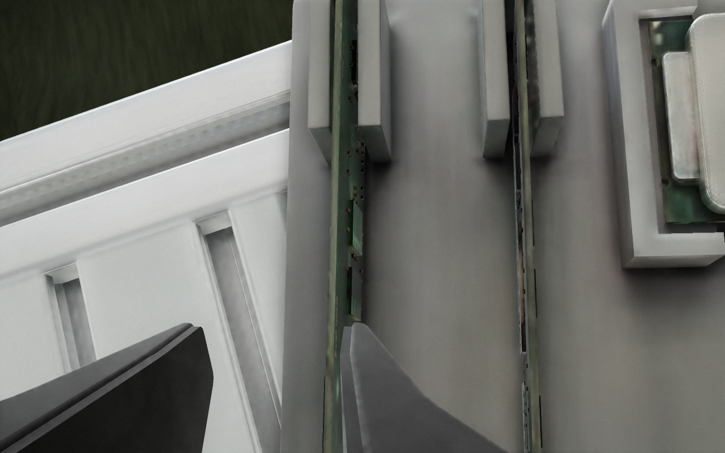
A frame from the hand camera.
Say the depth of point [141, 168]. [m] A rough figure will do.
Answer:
approx. 0.20 metres
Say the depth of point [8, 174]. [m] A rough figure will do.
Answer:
approx. 0.20 metres
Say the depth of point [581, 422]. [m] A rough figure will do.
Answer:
approx. 0.16 metres
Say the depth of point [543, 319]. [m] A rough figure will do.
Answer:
approx. 0.16 metres
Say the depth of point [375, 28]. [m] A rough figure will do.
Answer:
approx. 0.16 metres
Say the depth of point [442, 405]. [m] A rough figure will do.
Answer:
approx. 0.16 metres
